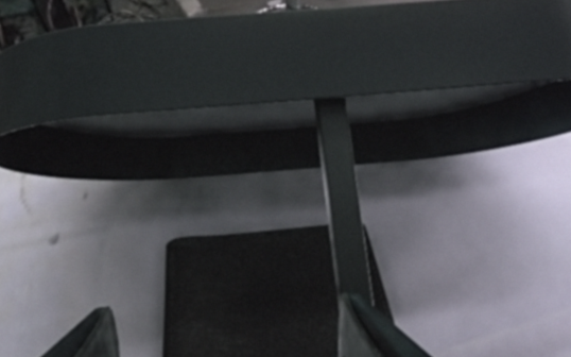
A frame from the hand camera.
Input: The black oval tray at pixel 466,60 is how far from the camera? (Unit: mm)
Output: ~145 mm
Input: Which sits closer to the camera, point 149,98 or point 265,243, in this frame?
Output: point 149,98
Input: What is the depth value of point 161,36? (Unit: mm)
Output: ~138 mm
